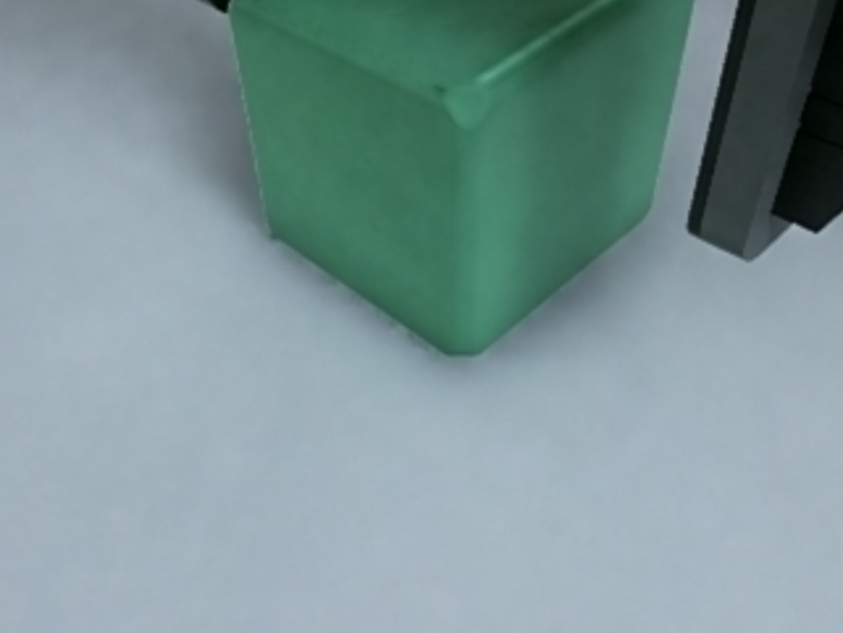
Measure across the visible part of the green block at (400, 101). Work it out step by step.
True span ≈ 6.9 cm
Edge pixels: (236, 54), (658, 175)
Span in pixels = √((658 − 236)² + (175 − 54)²) = 439 px
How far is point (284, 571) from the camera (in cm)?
12.0
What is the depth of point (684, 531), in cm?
11.7
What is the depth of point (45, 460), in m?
0.14
